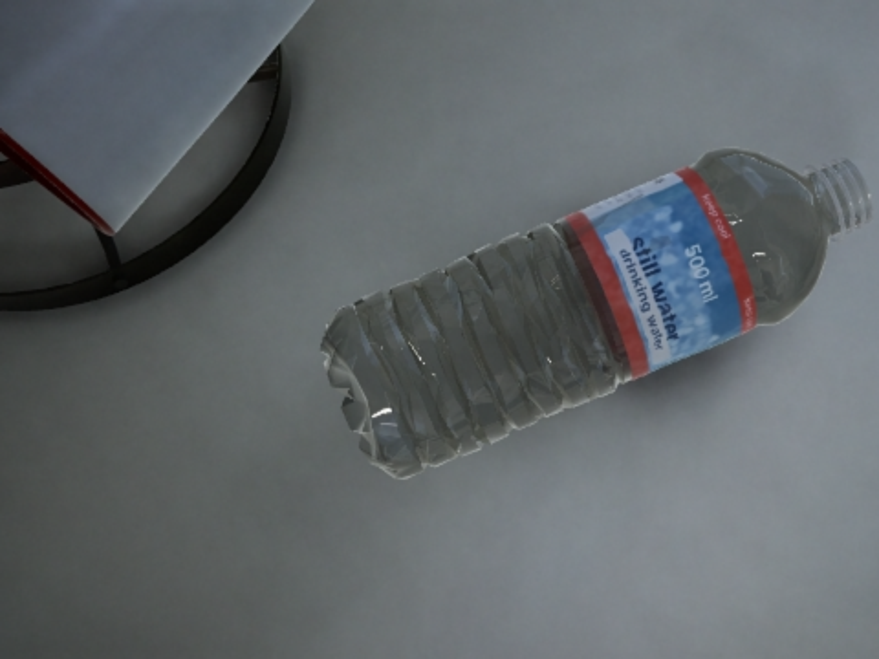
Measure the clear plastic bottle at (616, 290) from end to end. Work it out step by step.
Actual size ≈ 19.4 cm
Endpoints: (340, 406), (867, 185)
Size in the image = √((867 - 340)² + (406 - 185)²) = 571 px
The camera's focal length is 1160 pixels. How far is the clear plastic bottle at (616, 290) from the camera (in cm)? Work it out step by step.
Depth = focal length × actual size / size in the image = 1160 × 19.4 / 571 = 39.4 cm
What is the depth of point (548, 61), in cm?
49.4
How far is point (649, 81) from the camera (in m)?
0.484
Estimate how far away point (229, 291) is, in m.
0.460
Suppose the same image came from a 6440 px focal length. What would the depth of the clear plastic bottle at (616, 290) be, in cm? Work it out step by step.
Depth = focal length × actual size / size in the image = 6440 × 19.4 / 571 = 218.8 cm
